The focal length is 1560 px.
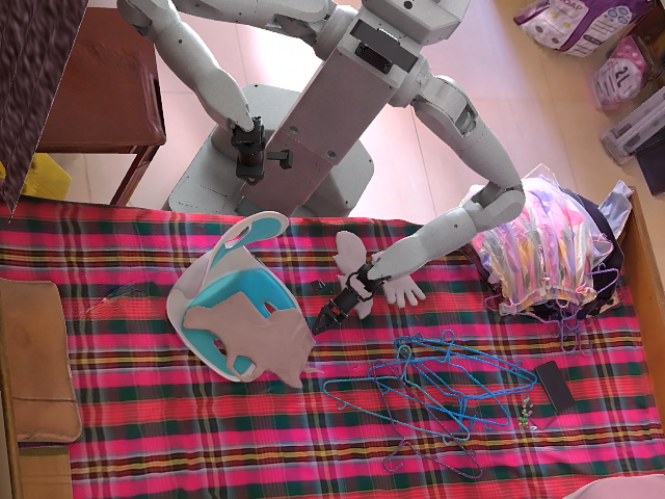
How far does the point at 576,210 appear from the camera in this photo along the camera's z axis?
4.66 m

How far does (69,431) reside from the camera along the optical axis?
12.625ft

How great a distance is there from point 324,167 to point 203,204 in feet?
1.69

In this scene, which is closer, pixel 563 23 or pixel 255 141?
pixel 255 141

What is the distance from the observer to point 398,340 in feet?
14.41

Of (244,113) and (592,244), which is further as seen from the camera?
(592,244)

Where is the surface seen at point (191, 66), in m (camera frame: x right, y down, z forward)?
(-0.339, -0.441, 3.746)

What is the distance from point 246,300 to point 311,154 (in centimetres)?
44.8

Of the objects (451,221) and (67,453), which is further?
(451,221)

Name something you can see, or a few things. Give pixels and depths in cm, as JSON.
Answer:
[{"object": "pink refill pouch", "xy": [622, 82], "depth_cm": 567.1}, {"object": "white glove", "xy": [391, 292], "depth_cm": 444.7}, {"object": "long grey box", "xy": [614, 142], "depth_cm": 567.9}, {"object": "pale pinkish-grey cloth", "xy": [287, 327], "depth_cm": 423.0}, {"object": "pastel striped garment", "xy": [560, 220], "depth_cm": 460.9}]

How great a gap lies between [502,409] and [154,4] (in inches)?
59.86

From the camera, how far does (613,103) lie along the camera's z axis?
5727 mm

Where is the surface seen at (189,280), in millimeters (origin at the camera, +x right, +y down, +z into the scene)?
(-375, 80, 4084)

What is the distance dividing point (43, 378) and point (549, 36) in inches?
104.75

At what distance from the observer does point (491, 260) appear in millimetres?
4489

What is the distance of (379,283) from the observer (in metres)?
4.24

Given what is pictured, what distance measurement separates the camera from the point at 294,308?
4.27 meters

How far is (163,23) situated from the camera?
12.394 ft
